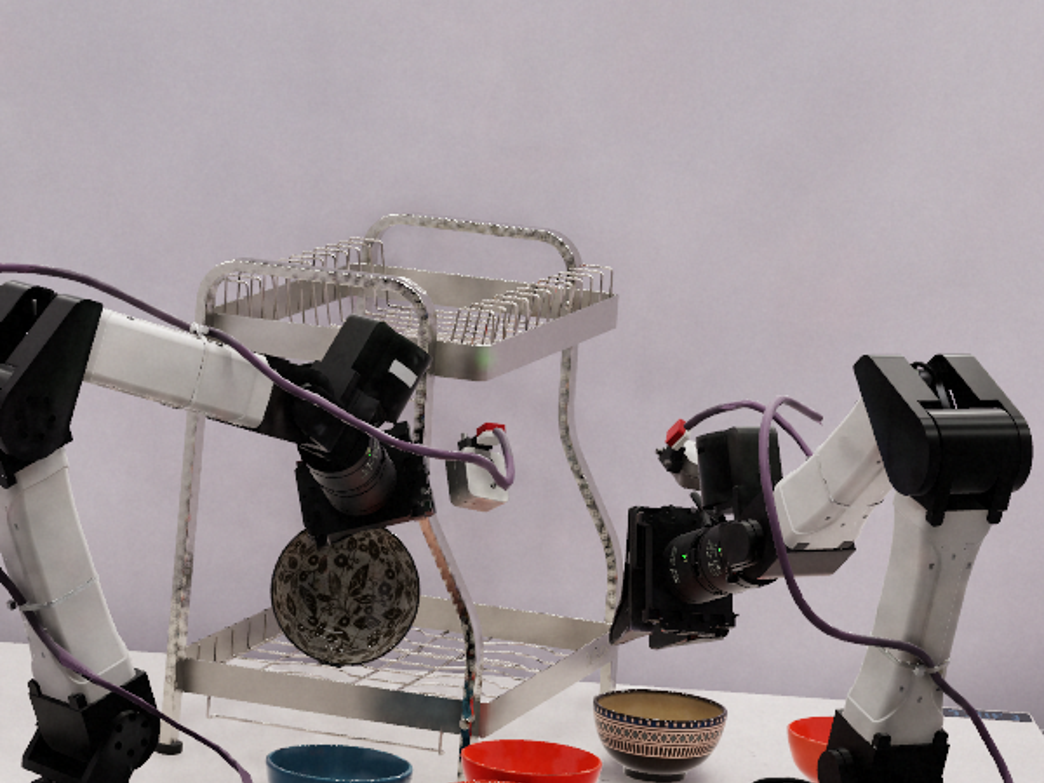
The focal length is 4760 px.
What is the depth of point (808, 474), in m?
3.621
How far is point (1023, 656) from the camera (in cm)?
442.9
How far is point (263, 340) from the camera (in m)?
3.892
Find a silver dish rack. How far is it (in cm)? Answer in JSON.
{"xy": [588, 317], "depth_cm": 409.5}
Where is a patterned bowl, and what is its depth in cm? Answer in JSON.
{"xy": [355, 575], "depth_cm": 382.0}
